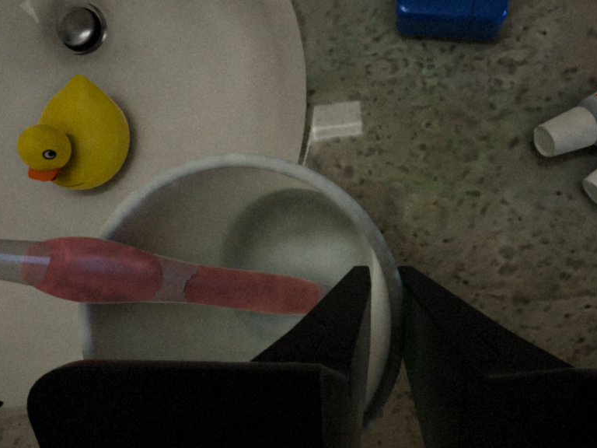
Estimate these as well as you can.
<question>Camera distance of point (441, 138)? In cm, please. Reply in plain English.</question>
<answer>The distance from the camera to point (441, 138) is 19.7 cm.</answer>
<question>The yellow duck at pixel (87, 124) is how far from the camera? In cm, please. Reply in plain English.</question>
<answer>Measured from the camera, the yellow duck at pixel (87, 124) is 32.5 cm away.</answer>
<question>From where this photo was taken, how far away is the toothbrush at pixel (55, 269)? In cm, please. Reply in plain English.</question>
<answer>From the viewpoint of this photo, the toothbrush at pixel (55, 269) is 8.1 cm away.</answer>
<question>Need the farther of the basin drain stopper at pixel (71, 33) and point (465, 260) from the camera. Reply in plain English.</question>
<answer>Between the basin drain stopper at pixel (71, 33) and point (465, 260), the object deeper in the scene is the basin drain stopper at pixel (71, 33).</answer>
<question>How far is point (295, 285) from me, looking through this camera? In cm, please. Reply in plain English.</question>
<answer>The picture puts point (295, 285) at a depth of 13.7 cm.</answer>
